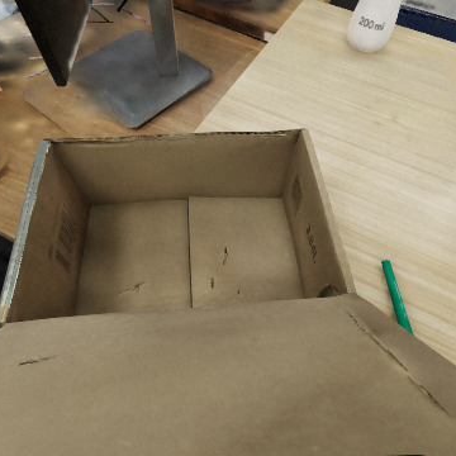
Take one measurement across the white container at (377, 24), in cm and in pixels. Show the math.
Real span ≈ 6.6 cm
Endpoints: (352, 15), (392, 29)
Span in pixels = √((392 - 352)² + (29 - 15)²) = 42 px
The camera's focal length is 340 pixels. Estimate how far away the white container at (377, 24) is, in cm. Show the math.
Depth = focal length · real span / span in pixels = 340 · 6.6 / 42 = 53.4 cm
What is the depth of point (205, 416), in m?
0.12
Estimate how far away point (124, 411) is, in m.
0.13
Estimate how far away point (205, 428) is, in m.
0.12
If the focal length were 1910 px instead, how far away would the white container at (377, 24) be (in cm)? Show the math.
Depth = focal length · real span / span in pixels = 1910 · 6.6 / 42 = 300.1 cm
